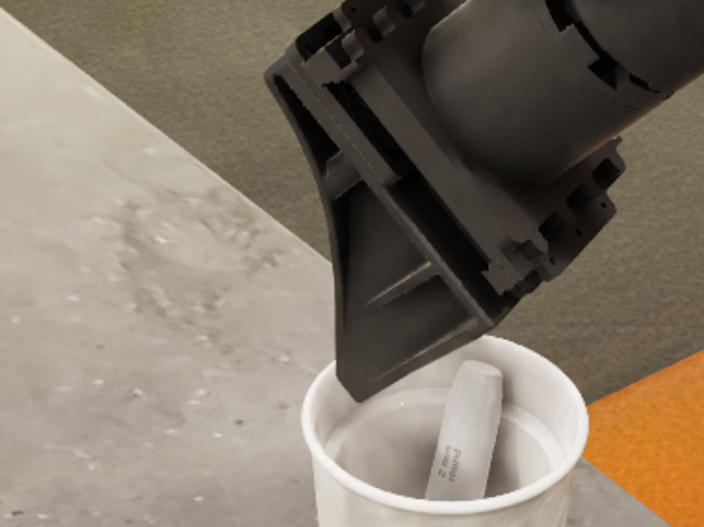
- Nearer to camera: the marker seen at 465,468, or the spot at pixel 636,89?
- the spot at pixel 636,89
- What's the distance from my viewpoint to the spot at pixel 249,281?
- 108.3 centimetres
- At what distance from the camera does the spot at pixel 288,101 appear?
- 70.1 centimetres
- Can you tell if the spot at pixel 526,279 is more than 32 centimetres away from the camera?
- yes
